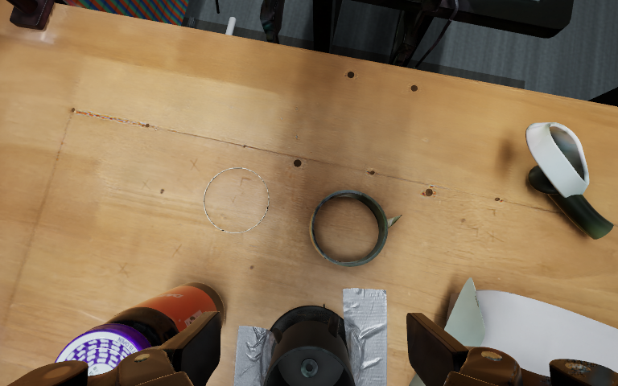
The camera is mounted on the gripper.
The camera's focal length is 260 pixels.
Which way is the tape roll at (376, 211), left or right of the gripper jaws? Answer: That's right.
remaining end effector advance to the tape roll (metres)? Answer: The tape roll: 0.152m.
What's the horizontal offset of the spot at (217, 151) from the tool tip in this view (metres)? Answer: 0.115m left to line up with the spot at (217, 151).
